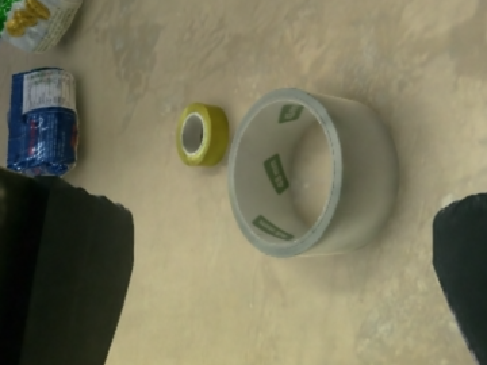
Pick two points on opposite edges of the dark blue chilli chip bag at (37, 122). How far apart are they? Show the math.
True size: about 8.2 cm
Endpoints: (7, 122), (78, 122)
Apparent size = 78 - 7 = 71 px
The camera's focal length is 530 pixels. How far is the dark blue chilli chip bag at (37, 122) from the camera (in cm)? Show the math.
Depth = focal length * true size / apparent size = 530 * 8.2 / 71 = 61.2 cm
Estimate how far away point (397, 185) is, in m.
0.271
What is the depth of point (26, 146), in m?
0.584
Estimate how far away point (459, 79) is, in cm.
25.2
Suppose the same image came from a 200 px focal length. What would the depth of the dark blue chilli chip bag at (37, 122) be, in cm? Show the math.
Depth = focal length * true size / apparent size = 200 * 8.2 / 71 = 23.1 cm
